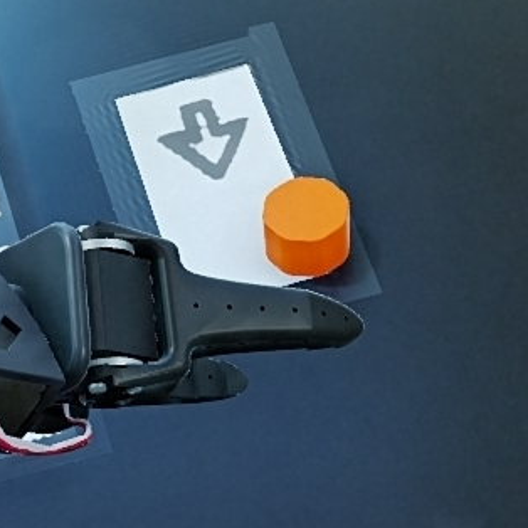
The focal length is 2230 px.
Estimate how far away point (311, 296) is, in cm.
62.9
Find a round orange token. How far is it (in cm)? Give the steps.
Location: (322, 226)
Endpoints: (306, 178), (306, 277)
Span in the image = 277 - 178 = 99 px
Physical span: about 3.5 cm
Distance from the camera = focal length * physical span / span in the image = 2230 * 3.5 / 99 = 78.8 cm
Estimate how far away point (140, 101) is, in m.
0.861
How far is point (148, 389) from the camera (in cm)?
61.0
